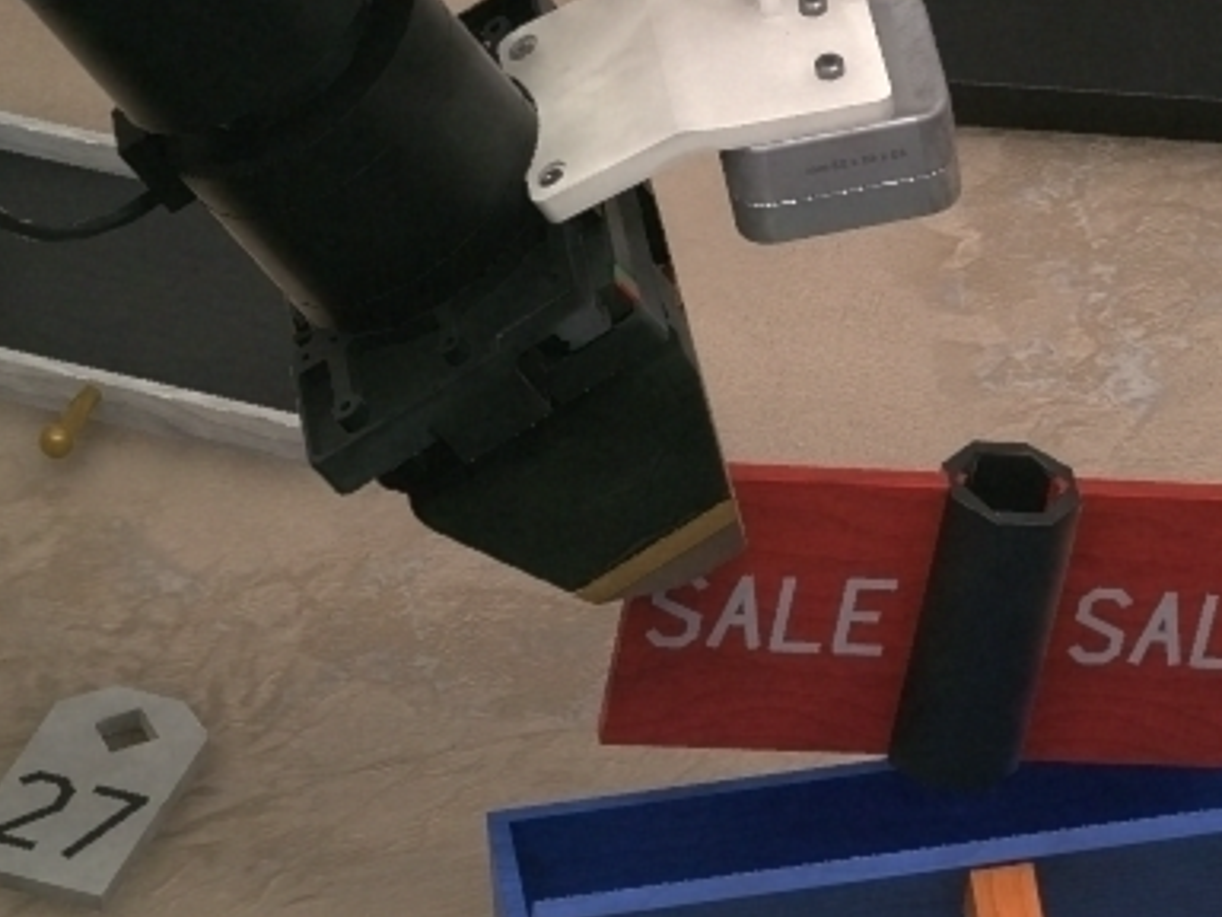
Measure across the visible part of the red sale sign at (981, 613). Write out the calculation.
Physical span ≈ 7.1 cm
Endpoints: (957, 792), (1004, 443)
Span in pixels = √((1004 − 957)² + (792 − 443)²) = 352 px
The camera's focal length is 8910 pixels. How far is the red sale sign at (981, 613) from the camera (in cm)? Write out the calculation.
Depth = focal length × physical span / span in pixels = 8910 × 7.1 / 352 = 179.7 cm
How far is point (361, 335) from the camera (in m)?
1.622
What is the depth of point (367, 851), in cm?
188.6
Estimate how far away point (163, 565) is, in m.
1.962
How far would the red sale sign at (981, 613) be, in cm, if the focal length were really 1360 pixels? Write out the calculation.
Depth = focal length × physical span / span in pixels = 1360 × 7.1 / 352 = 27.4 cm
